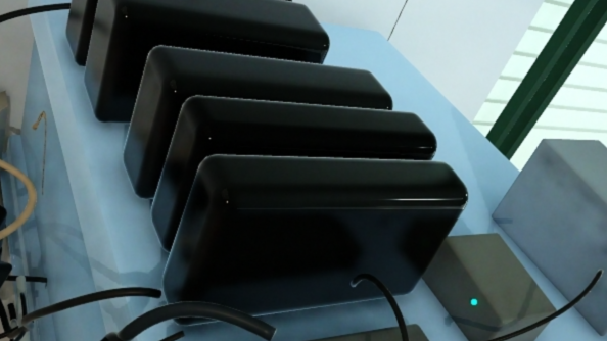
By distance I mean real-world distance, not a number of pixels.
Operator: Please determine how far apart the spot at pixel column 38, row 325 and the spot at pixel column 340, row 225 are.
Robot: 0.366 m
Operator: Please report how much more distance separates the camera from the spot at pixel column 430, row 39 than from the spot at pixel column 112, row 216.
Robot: 0.574 m
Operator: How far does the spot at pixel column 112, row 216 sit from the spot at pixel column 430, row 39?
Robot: 0.703 m
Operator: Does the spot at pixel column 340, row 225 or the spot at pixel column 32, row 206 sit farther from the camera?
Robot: the spot at pixel column 32, row 206
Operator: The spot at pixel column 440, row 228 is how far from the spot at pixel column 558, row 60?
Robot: 1.007 m
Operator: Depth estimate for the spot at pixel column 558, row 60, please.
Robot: 1.298 m
